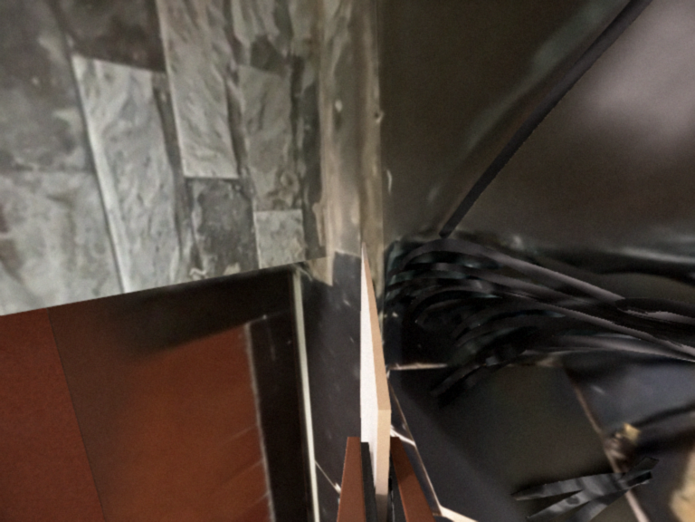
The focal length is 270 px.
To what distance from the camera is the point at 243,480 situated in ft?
1.61

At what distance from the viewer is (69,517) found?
0.34m

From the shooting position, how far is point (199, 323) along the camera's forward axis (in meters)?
0.41

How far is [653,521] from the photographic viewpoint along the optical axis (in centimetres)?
17.9

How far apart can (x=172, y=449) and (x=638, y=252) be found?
57.9cm

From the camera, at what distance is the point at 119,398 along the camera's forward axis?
35.8cm

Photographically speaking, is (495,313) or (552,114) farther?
(495,313)

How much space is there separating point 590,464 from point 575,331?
102 millimetres

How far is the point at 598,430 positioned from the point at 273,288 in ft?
1.39

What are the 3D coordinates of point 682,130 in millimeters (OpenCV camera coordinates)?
(180, -70, 146)

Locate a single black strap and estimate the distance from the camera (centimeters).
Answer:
(537, 119), 19.1 centimeters

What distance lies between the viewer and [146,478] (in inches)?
15.36

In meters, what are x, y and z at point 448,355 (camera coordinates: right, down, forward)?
(0.105, 0.098, 0.282)

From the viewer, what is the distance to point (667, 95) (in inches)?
5.83

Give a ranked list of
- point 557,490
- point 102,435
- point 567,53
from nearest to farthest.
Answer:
1. point 567,53
2. point 557,490
3. point 102,435

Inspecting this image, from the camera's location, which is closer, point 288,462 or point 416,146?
point 416,146

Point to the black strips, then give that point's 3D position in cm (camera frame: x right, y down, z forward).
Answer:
(595, 310), at (15.7, 3.1, 17.2)

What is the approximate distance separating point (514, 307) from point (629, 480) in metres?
0.12

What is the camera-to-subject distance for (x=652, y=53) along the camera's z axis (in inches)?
5.90
